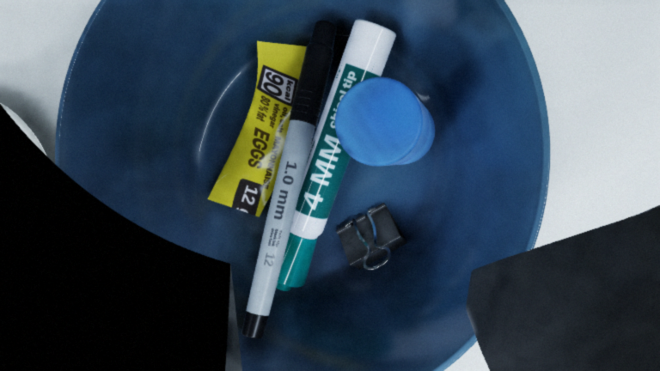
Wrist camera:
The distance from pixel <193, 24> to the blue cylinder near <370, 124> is 97 millimetres.
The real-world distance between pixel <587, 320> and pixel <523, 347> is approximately 22 millimetres.
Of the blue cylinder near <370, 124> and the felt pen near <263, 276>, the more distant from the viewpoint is the felt pen.
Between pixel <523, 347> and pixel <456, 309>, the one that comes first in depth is pixel <523, 347>.
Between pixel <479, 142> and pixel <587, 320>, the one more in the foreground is pixel <587, 320>.
